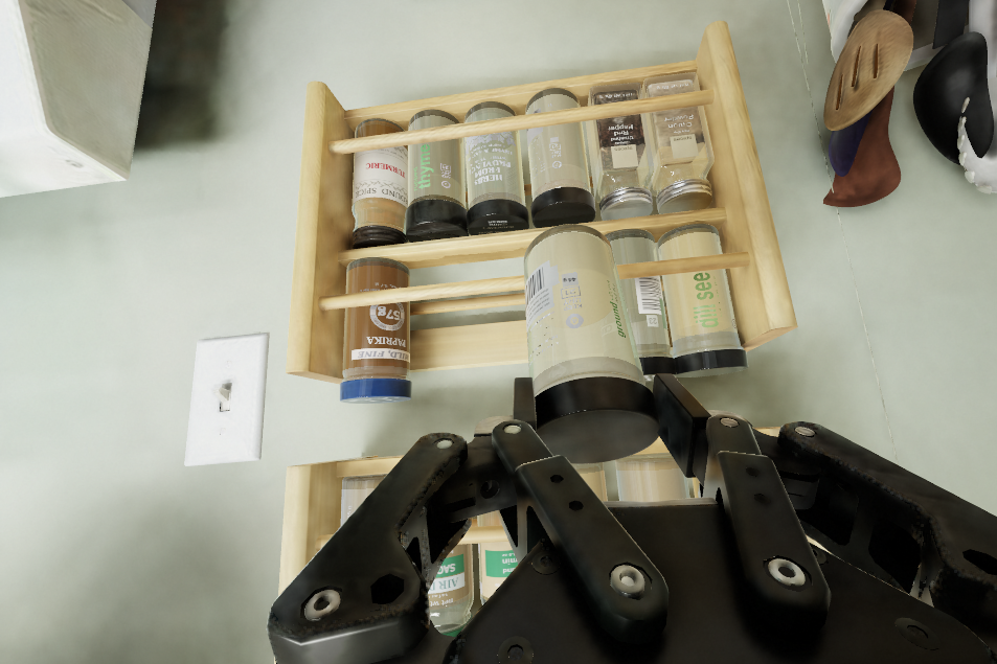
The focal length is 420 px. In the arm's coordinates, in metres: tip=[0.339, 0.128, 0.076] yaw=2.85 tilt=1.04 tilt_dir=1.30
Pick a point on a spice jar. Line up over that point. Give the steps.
Spice jar: at (568, 313)
Where the gripper would land: (582, 305)
Offset right in the picture ~ -0.007 m
Offset up in the picture ~ 0.002 m
Picture right, in the arm's axes = (cos(yaw), sin(yaw)) = (cos(2.85), sin(2.85)) = (-0.958, 0.287)
Picture up, in the arm's axes = (-sin(yaw), cos(yaw)) = (-0.287, -0.958)
Move = offset right * picture right + offset up * picture up = -0.007 * (-0.958, 0.287) + 0.002 * (-0.287, -0.958) = (0.006, -0.004) m
Target = tip + move = (0.339, 0.128) + (0.006, -0.004) = (0.345, 0.124) m
Distance to move = sqrt(0.006**2 + (-0.004)**2) = 0.007 m
Lined up before moving (within 0.02 m)? 0.007 < 0.02, so yes
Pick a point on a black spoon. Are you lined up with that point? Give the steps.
Black spoon: at (970, 64)
Where the gripper would land: (582, 305)
Offset right in the picture ~ 0.339 m
Offset up in the picture ~ -0.088 m, ignoring height (the point only appears above the landing spot because of the viewpoint)
Picture right, in the arm's axes = (cos(yaw), sin(yaw)) = (cos(2.85), sin(2.85)) = (-0.958, 0.287)
Picture up, in the arm's axes = (-sin(yaw), cos(yaw)) = (-0.287, -0.958)
Move = offset right * picture right + offset up * picture up = 0.339 * (-0.958, 0.287) + (-0.088) * (-0.287, -0.958) = (-0.300, 0.182) m
Target = tip + move = (0.339, 0.128) + (-0.300, 0.182) = (0.039, 0.310) m
Distance to move = sqrt((-0.300)**2 + 0.182**2) = 0.351 m
Lined up (within 0.02 m)? 0.351 >= 0.02, so no
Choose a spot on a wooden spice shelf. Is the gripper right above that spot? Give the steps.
Wooden spice shelf: at (318, 349)
Where the gripper would land: (582, 305)
Offset right in the picture ~ -0.163 m
Offset up in the picture ~ -0.121 m
Picture right, in the arm's axes = (cos(yaw), sin(yaw)) = (cos(2.85), sin(2.85)) = (-0.958, 0.287)
Picture up, in the arm's axes = (-sin(yaw), cos(yaw)) = (-0.287, -0.958)
Move = offset right * picture right + offset up * picture up = -0.163 * (-0.958, 0.287) + (-0.121) * (-0.287, -0.958) = (0.191, 0.069) m
Target = tip + move = (0.339, 0.128) + (0.191, 0.069) = (0.530, 0.197) m
Distance to move = sqrt(0.191**2 + 0.069**2) = 0.203 m
Lined up (within 0.02 m)? 0.203 >= 0.02, so no
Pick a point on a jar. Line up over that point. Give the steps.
Jar: at (702, 307)
Where the gripper would land: (582, 305)
Offset right in the picture ~ 0.100 m
Offset up in the picture ~ -0.101 m
Picture right, in the arm's axes = (cos(yaw), sin(yaw)) = (cos(2.85), sin(2.85)) = (-0.958, 0.287)
Picture up, in the arm's axes = (-sin(yaw), cos(yaw)) = (-0.287, -0.958)
Move = offset right * picture right + offset up * picture up = 0.100 * (-0.958, 0.287) + (-0.101) * (-0.287, -0.958) = (-0.067, 0.125) m
Target = tip + move = (0.339, 0.128) + (-0.067, 0.125) = (0.272, 0.253) m
Distance to move = sqrt((-0.067)**2 + 0.125**2) = 0.142 m
Lined up before moving (within 0.02 m)? 0.142 >= 0.02, so no
